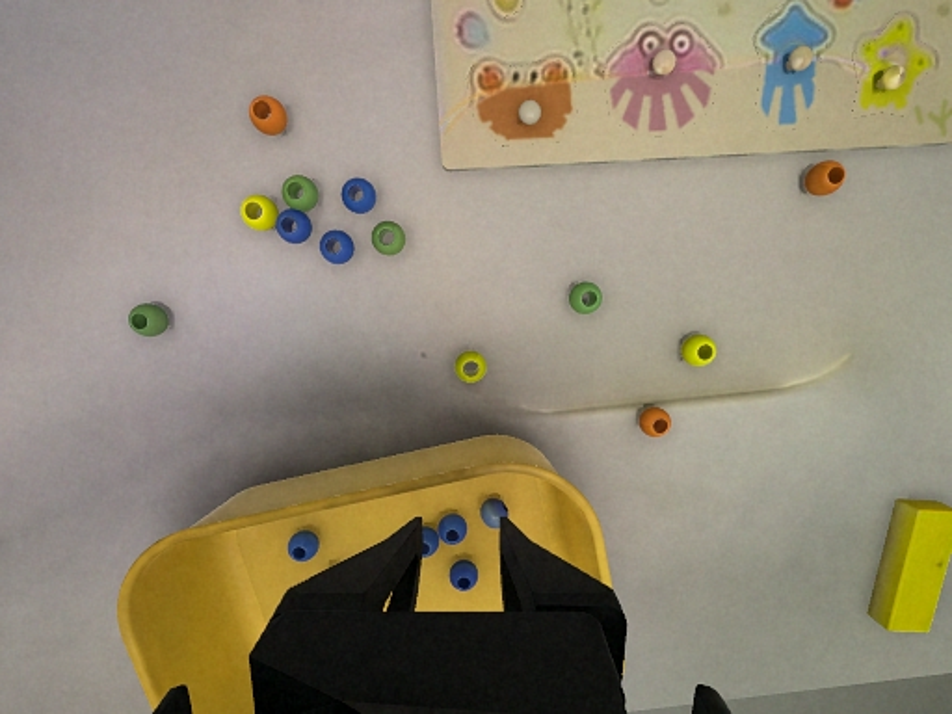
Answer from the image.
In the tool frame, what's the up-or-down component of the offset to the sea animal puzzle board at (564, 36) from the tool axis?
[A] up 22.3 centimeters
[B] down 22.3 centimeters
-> [A]
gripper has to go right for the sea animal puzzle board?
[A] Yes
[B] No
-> [A]
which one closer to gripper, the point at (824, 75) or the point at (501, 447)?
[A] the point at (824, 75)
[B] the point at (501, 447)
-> [B]
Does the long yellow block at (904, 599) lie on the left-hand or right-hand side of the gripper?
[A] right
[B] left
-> [A]
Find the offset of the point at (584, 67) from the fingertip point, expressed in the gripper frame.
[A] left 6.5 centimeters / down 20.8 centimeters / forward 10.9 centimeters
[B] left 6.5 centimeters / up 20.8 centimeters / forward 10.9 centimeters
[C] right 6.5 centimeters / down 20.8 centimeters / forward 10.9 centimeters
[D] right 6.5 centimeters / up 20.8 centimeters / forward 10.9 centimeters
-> [D]
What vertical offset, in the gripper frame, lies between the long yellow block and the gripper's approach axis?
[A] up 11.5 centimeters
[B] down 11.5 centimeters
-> [B]
